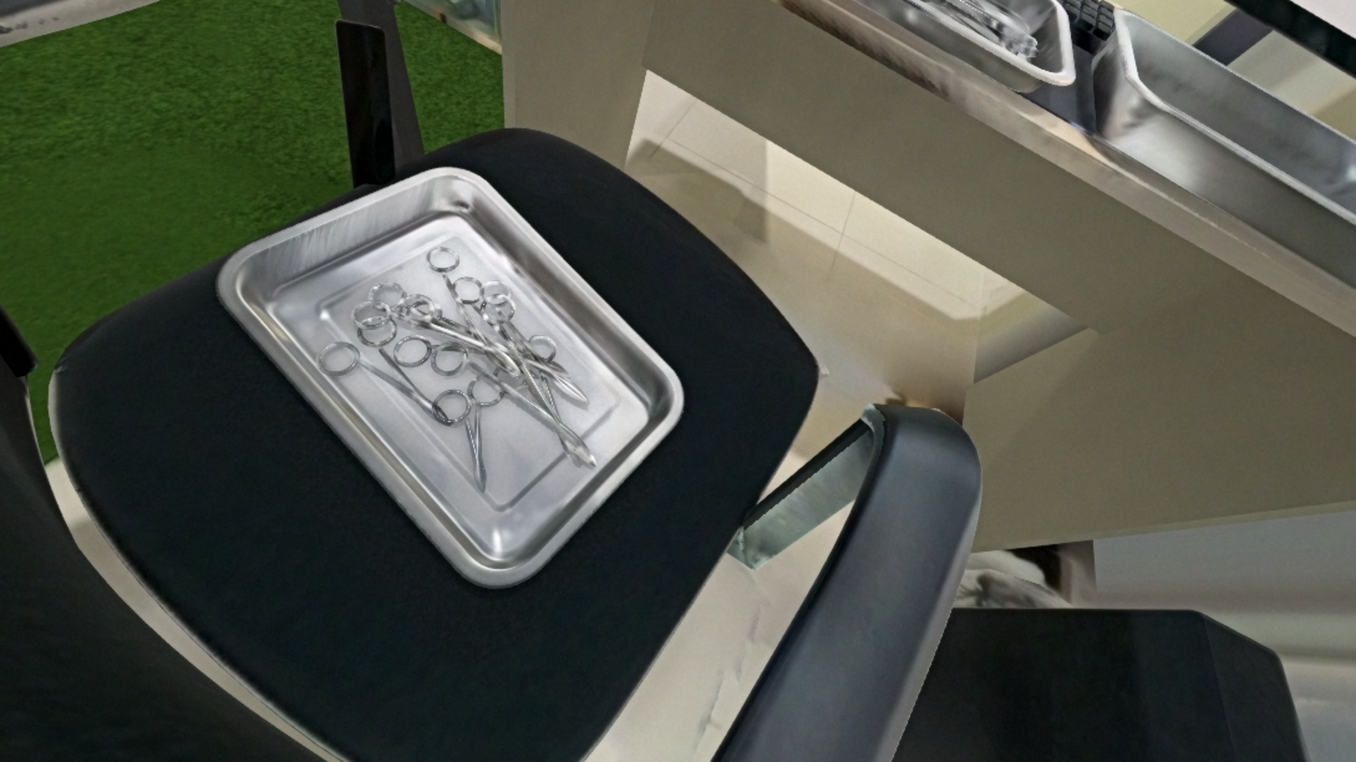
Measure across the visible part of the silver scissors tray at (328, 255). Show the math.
True size ≈ 31.9 cm
Edge pixels: (317, 216), (600, 506)
Size in the image = √((600 - 317)² + (506 - 216)²) = 405 px
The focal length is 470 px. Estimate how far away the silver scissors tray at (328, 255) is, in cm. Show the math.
Distance = focal length × true size / size in the image = 470 × 31.9 / 405 = 37.0 cm
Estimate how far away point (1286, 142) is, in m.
0.463
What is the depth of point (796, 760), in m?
0.195
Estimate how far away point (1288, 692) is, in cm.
49.9
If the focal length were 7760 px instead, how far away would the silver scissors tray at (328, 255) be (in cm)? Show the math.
Distance = focal length × true size / size in the image = 7760 × 31.9 / 405 = 611.2 cm
